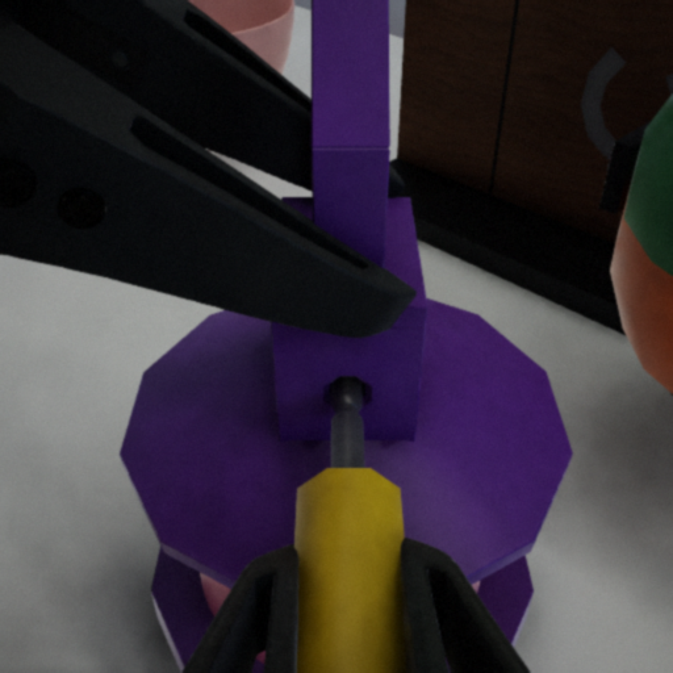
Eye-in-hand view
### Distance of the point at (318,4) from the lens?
0.117 m

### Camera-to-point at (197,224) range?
0.111 m

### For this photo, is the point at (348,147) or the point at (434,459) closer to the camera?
The point at (348,147)

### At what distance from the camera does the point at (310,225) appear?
0.122 m

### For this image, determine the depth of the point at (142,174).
0.104 m

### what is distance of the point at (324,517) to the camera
0.115 m

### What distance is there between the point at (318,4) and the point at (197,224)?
0.040 m

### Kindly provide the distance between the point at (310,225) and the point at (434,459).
0.059 m

